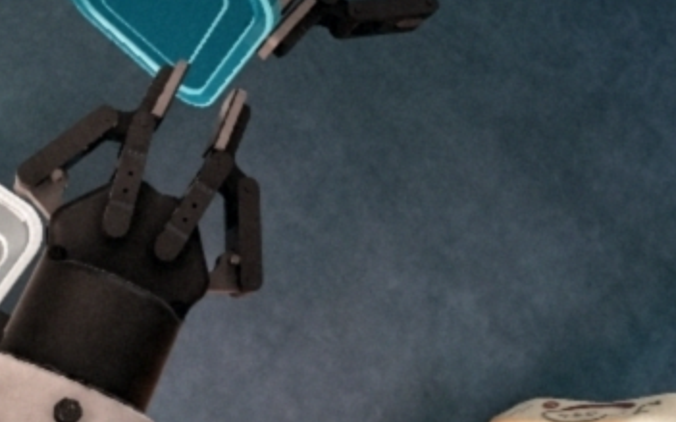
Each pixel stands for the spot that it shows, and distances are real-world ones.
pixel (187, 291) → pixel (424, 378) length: 31.2 cm
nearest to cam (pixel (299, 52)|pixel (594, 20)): Pixel (299, 52)
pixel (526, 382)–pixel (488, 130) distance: 22.1 cm
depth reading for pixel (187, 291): 37.8 cm
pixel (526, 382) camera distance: 68.1 cm
